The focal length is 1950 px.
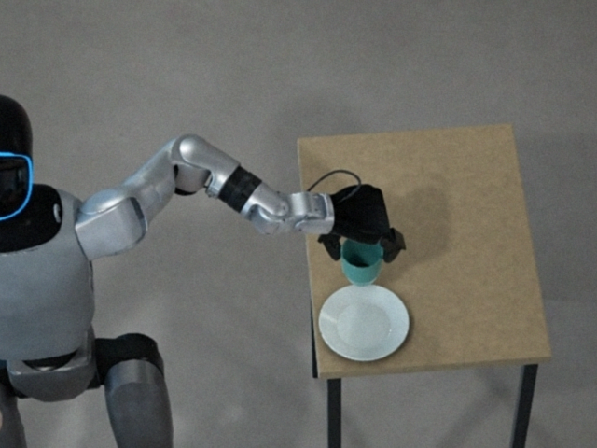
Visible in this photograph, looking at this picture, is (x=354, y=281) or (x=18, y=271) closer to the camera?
(x=18, y=271)

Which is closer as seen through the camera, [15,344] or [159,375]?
[15,344]

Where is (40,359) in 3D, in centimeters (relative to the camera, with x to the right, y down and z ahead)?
(-38.3, 20.1, 289.2)

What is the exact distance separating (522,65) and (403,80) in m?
0.257

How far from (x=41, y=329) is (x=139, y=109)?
140.9 centimetres

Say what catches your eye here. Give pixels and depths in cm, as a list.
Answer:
- plate [352, 320]: 294.8 cm

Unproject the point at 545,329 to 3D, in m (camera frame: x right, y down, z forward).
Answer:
(0.371, 0.158, 2.939)

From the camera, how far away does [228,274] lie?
386.3cm

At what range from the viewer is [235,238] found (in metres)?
3.912

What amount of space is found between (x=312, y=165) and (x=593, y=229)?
0.979 metres

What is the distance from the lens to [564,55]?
416.3cm

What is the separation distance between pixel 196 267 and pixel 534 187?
2.327ft

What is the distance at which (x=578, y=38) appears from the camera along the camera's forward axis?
13.742 feet

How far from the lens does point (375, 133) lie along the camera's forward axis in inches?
124.11

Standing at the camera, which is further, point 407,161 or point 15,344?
point 407,161

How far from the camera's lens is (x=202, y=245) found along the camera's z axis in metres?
3.904

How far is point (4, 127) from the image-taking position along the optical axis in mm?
2493

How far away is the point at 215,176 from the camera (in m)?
2.772
